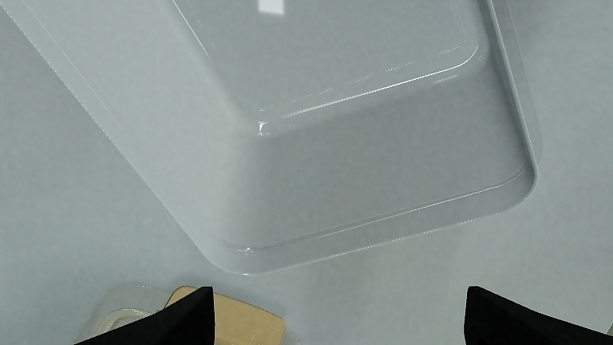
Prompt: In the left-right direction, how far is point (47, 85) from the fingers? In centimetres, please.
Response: left by 10.6 centimetres

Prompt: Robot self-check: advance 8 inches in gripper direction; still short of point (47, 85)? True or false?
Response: false

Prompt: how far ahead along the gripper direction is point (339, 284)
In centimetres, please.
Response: 14.7 centimetres

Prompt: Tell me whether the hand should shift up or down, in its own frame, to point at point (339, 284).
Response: down

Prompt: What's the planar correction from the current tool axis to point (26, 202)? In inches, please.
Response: left by 5.1 inches and down by 1.1 inches

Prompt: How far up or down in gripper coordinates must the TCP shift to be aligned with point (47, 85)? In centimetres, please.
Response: up by 3.0 centimetres

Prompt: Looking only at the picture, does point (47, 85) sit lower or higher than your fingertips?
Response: higher

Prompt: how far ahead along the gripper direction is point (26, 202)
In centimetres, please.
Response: 12.8 centimetres

